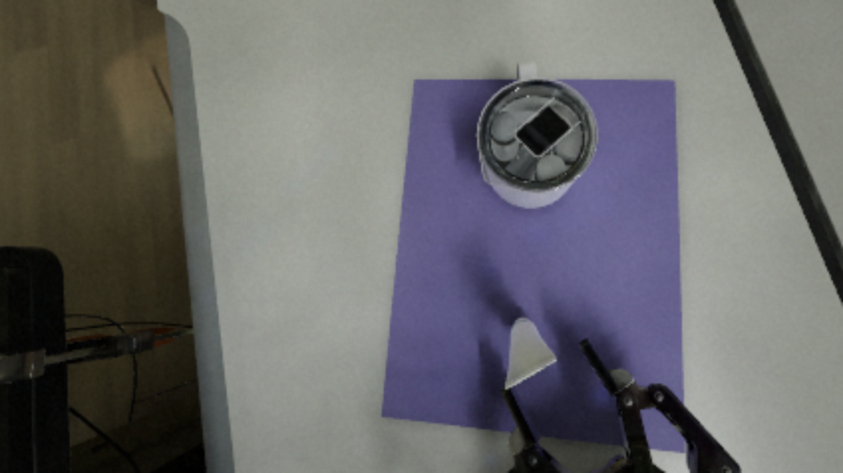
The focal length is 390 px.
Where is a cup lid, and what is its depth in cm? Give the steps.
Position in the image: (527, 116)
Endpoints: (477, 135), (598, 135)
Span in the image = 598 - 477 = 121 px
Physical span ≈ 8.6 cm
Distance = focal length · physical span / span in the image = 390 · 8.6 / 121 = 27.7 cm
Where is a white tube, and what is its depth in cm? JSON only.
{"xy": [525, 356], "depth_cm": 23.5}
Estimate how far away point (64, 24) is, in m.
1.387
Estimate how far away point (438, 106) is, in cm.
40.0
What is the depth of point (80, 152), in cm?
128.4
